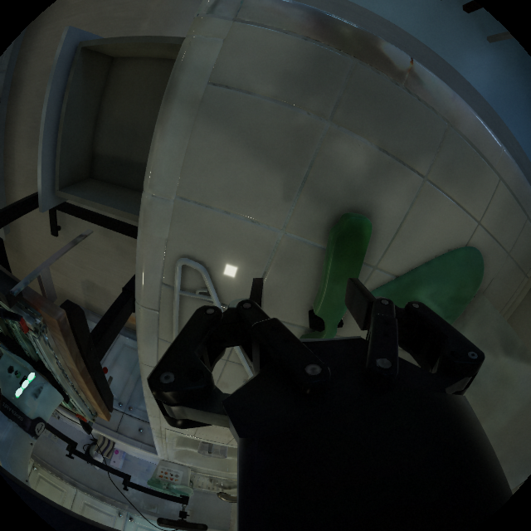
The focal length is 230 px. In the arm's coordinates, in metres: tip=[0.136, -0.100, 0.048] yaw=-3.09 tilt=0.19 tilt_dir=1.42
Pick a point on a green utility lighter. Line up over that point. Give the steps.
Green utility lighter: pixel (326, 308)
Spot straight below the gripper: (297, 246)
Offset right in the image ≈ 0.035 m
Offset up in the image ≈ -0.064 m
Image right, in the arm's axes = (cos(yaw), sin(yaw)) = (cos(-3.09), sin(-3.09)) = (-0.999, -0.052)
Image up, in the arm's axes = (-sin(yaw), cos(yaw)) = (0.052, -0.999)
Move = offset right × image right + offset up × image up = 0.035 × (-0.999, -0.052) + (-0.064) × (0.052, -0.999) = (-0.038, 0.062) m
Target = tip + move = (0.136, -0.100) + (-0.038, 0.062) = (0.098, -0.038) m
Distance to move = √((-0.038)² + 0.062²) = 0.073 m
Already lined up (within 0.02 m)? 0.073 ≥ 0.02, so no
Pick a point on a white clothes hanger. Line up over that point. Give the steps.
White clothes hanger: pixel (187, 261)
Spot straight below the gripper: (297, 246)
Offset right in the image ≈ -0.113 m
Offset up in the image ≈ -0.017 m
Image right, in the arm's axes = (cos(yaw), sin(yaw)) = (cos(-3.09), sin(-3.09)) = (-0.999, -0.052)
Image up, in the arm's axes = (-sin(yaw), cos(yaw)) = (0.052, -0.999)
Move = offset right × image right + offset up × image up = -0.113 × (-0.999, -0.052) + (-0.017) × (0.052, -0.999) = (0.112, 0.023) m
Target = tip + move = (0.136, -0.100) + (0.112, 0.023) = (0.248, -0.077) m
Distance to move = √(0.112² + 0.023²) = 0.114 m
Already lined up (within 0.02 m)? 0.114 ≥ 0.02, so no
